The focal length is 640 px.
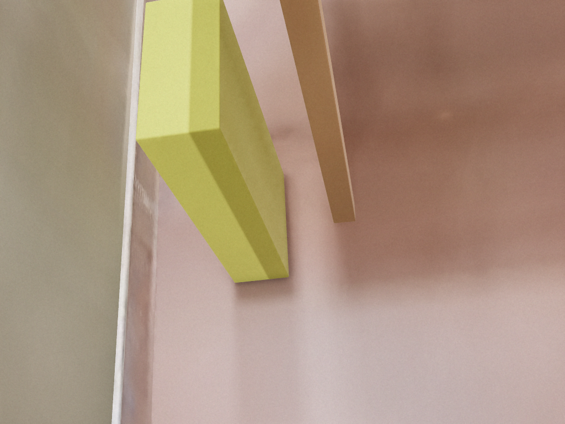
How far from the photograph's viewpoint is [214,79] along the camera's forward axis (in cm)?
63.3

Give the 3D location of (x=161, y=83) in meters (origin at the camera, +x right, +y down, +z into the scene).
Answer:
(-0.121, -0.129, 0.643)

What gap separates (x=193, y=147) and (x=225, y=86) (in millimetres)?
74

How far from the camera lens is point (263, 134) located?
0.87 meters

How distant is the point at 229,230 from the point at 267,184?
0.10 meters

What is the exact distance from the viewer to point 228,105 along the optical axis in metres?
0.66

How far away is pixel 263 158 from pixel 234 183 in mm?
156

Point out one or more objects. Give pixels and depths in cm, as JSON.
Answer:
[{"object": "yellow box", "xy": [184, 83], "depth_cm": 63.8}]

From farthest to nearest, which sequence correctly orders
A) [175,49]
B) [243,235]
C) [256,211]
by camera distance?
1. [243,235]
2. [256,211]
3. [175,49]

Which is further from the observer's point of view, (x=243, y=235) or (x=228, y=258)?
(x=228, y=258)

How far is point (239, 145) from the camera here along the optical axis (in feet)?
2.27

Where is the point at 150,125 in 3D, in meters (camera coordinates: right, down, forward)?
(-0.128, -0.084, 0.621)

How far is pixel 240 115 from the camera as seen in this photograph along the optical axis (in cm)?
71.9

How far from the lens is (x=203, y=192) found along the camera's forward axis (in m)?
0.71

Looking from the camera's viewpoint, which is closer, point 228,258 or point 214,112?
point 214,112

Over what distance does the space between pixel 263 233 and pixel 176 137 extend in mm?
237

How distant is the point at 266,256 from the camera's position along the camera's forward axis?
88.2 cm

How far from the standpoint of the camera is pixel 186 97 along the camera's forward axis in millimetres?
629
